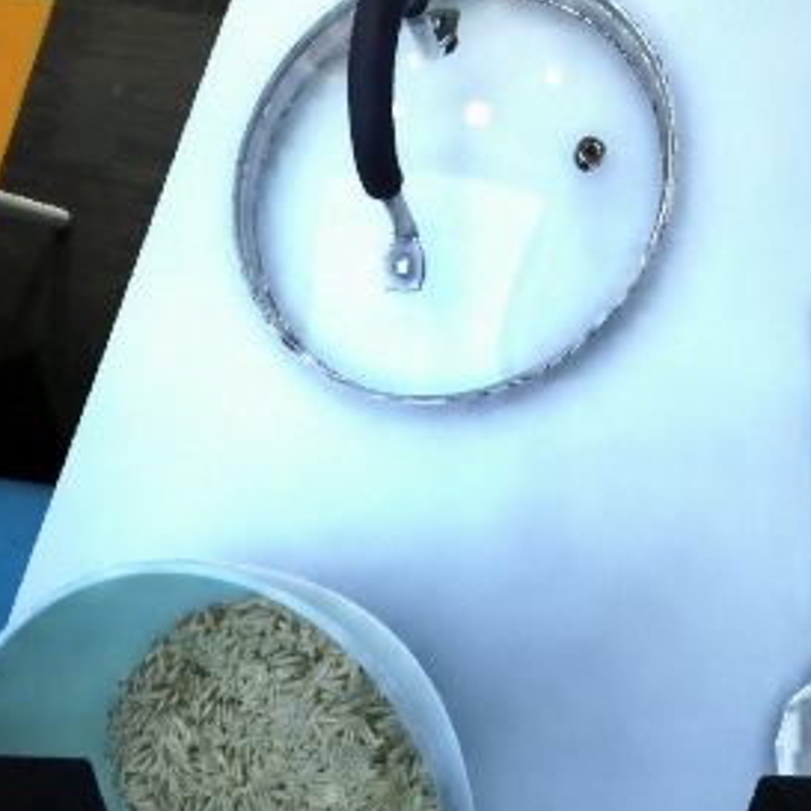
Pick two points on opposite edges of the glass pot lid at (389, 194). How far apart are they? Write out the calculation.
Actual size ≈ 16.4 cm
Edges: (232, 194), (673, 194)
Size in the image = 673 − 232 = 441 px
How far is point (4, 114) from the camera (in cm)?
109.1
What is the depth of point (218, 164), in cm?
21.6
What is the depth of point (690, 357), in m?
0.169
